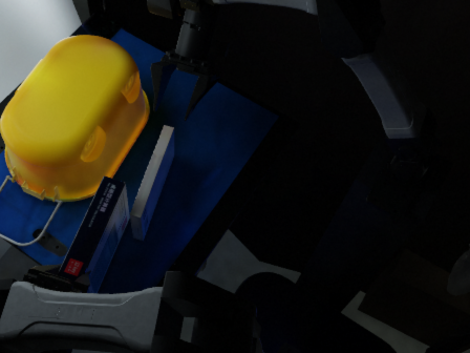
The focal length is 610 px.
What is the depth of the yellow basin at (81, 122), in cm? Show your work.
Actual size: about 22.4 cm
Edges: (5, 107), (114, 175)
Size in pixels = sqrt((114 - 5)^2 + (175 - 107)^2) = 128 px
Depth = focal length * actual size / size in pixels = 610 * 22.4 / 128 = 106.8 cm
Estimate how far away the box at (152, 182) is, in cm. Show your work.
Actual size: about 19.7 cm
Edges: (133, 236), (173, 127)
Size in pixels = sqrt((173 - 133)^2 + (236 - 127)^2) = 116 px
Depth = focal length * actual size / size in pixels = 610 * 19.7 / 116 = 103.6 cm
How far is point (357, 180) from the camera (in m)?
1.13
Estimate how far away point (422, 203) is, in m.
1.11
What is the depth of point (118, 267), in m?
1.02
